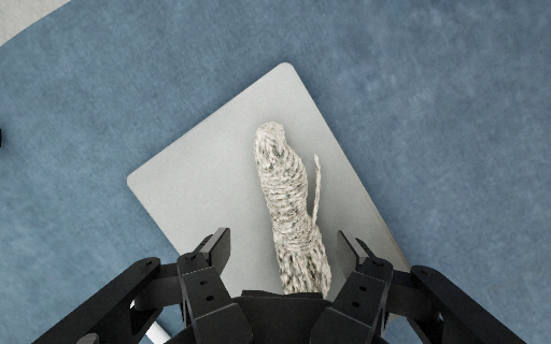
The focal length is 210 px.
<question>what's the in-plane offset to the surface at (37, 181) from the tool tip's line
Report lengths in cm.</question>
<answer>29.0 left and 2.6 up</answer>
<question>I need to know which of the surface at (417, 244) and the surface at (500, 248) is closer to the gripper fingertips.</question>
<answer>surface at (417, 244)</answer>
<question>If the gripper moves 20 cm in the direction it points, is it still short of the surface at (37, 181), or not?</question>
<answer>nope</answer>
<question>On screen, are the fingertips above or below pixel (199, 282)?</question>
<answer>above</answer>
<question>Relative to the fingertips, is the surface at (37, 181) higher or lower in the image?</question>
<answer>higher</answer>
